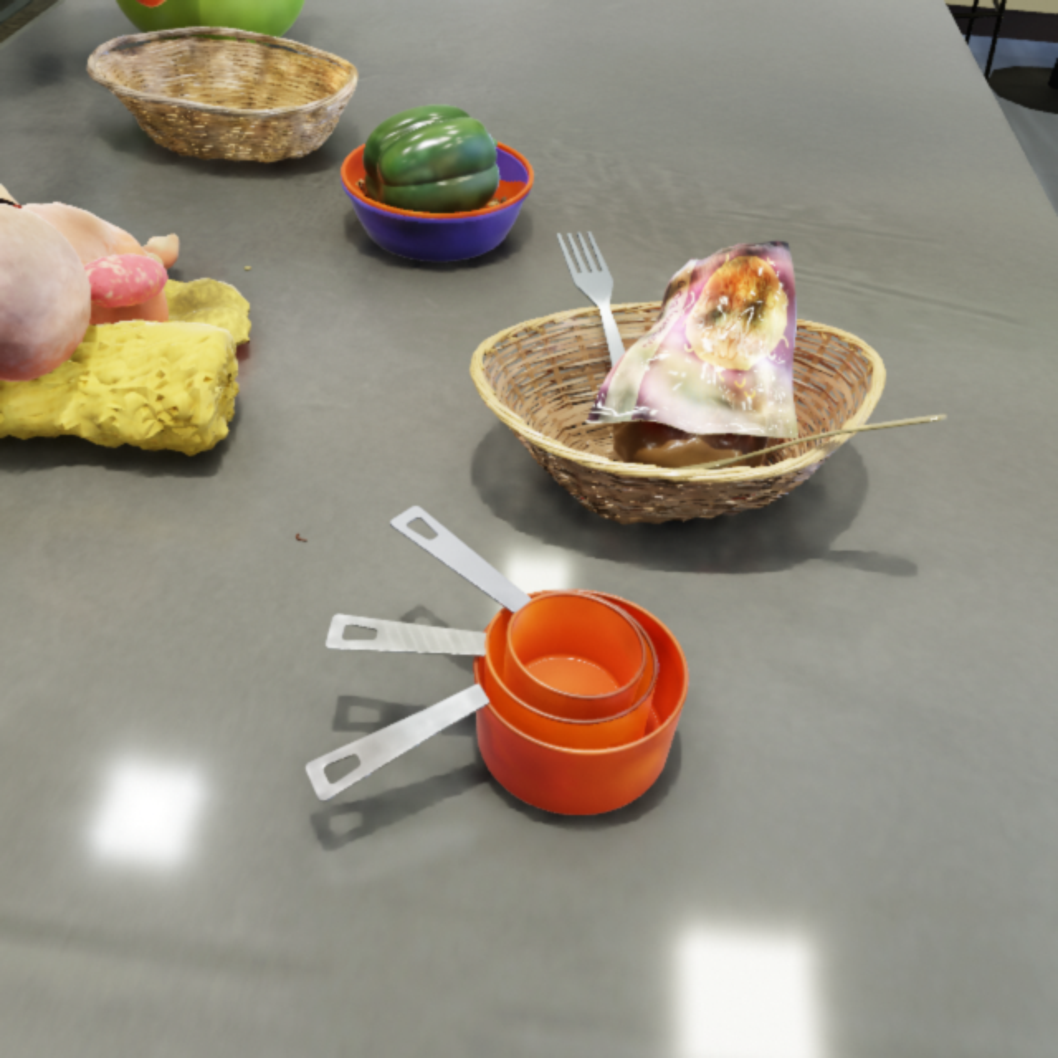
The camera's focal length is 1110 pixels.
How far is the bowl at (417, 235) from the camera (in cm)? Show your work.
Physical size: about 10.8 cm
Edge pixels: (357, 216), (508, 230)
Apparent size = sqrt((508 - 357)^2 + (230 - 216)^2) = 152 px
Distance from the camera = focal length * physical size / apparent size = 1110 * 10.8 / 152 = 78.9 cm
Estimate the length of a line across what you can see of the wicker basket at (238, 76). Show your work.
Physical size: about 18.4 cm
Edge pixels: (109, 90), (350, 97)
Apparent size = sqrt((350 - 109)^2 + (97 - 90)^2) = 241 px
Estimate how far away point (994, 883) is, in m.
0.45
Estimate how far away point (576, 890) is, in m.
0.44
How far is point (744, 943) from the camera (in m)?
0.42
